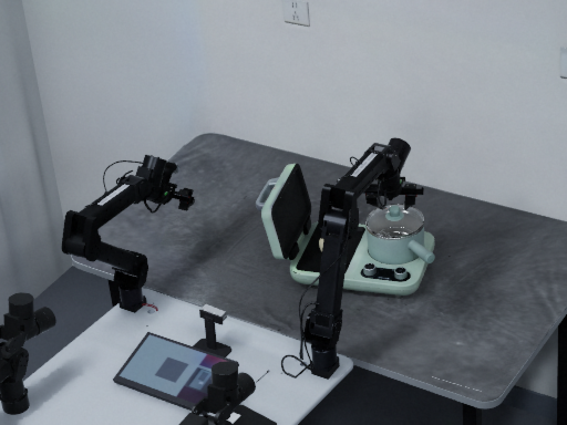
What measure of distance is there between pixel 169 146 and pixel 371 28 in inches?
38.64

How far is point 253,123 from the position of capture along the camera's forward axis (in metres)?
5.113

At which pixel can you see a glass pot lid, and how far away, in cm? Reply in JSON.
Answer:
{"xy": [395, 217], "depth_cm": 444.7}

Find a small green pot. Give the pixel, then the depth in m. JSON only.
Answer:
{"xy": [402, 254], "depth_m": 4.438}

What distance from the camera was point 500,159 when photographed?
15.332ft

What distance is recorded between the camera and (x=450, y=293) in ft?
14.507

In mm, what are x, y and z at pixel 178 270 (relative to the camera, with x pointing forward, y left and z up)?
(4612, 291, -162)

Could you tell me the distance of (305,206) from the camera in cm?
461.9

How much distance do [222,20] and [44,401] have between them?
1385 millimetres

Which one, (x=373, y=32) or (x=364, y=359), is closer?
(x=364, y=359)

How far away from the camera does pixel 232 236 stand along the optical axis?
472.8cm

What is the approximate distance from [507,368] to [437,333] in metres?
0.225

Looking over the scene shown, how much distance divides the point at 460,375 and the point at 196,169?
49.62 inches

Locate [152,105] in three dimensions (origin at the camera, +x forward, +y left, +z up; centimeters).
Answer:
(531.0, 42.1, 34.3)

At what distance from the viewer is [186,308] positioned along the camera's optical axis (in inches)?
175.64

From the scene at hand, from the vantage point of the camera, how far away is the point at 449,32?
453.3 cm

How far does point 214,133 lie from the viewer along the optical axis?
17.074 ft

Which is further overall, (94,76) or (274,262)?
(94,76)

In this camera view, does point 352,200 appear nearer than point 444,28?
Yes
